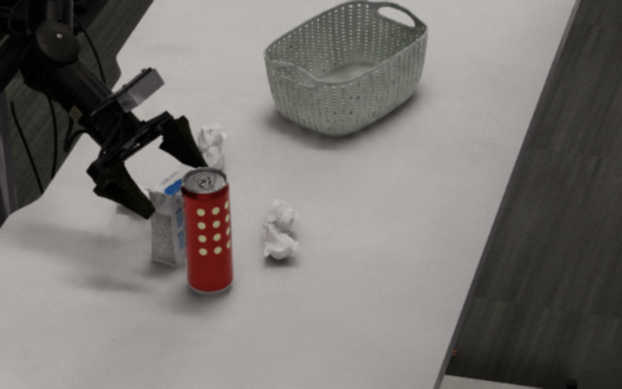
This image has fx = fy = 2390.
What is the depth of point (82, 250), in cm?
294.7
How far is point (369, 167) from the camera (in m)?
3.091
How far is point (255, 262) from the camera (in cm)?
291.7
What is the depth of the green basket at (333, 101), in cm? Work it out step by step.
Actual size ≈ 23.4 cm
Opposite edges: (276, 105), (426, 24)
Size in the image = √((426 − 276)² + (105 − 24)²) = 170 px
Distance = focal length × actual size ÷ size in the image = 2390 × 23.4 ÷ 170 = 329.0 cm
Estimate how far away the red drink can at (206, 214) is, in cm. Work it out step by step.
Actual size ≈ 15.4 cm
Opposite edges: (204, 167), (210, 294)
Size in the image = √((210 − 204)² + (294 − 167)²) = 127 px
Distance = focal length × actual size ÷ size in the image = 2390 × 15.4 ÷ 127 = 289.8 cm
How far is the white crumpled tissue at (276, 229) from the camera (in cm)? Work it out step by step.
Actual size ≈ 3.7 cm
Opposite edges: (263, 230), (293, 228)
Size in the image = √((293 − 263)² + (230 − 228)²) = 30 px
Distance = focal length × actual size ÷ size in the image = 2390 × 3.7 ÷ 30 = 294.8 cm
